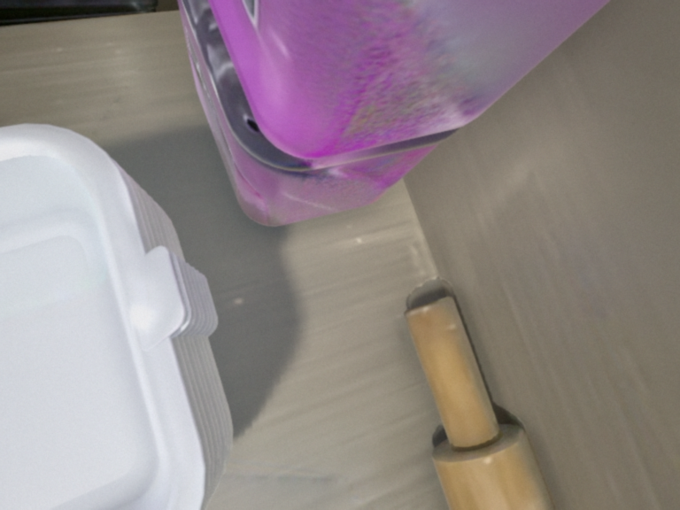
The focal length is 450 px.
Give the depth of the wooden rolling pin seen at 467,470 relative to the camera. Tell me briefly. Roughly 21.6 centimeters.
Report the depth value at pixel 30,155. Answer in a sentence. Its depth is about 14.5 centimeters.
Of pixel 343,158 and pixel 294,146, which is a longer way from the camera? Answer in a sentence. That would be pixel 343,158.
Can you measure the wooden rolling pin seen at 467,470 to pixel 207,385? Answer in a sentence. My estimate is 13.3 centimeters.
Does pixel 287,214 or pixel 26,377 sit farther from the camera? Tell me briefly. Looks like pixel 287,214.
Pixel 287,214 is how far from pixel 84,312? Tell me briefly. About 11.0 centimeters.
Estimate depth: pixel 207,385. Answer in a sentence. The depth is 17.0 centimeters.
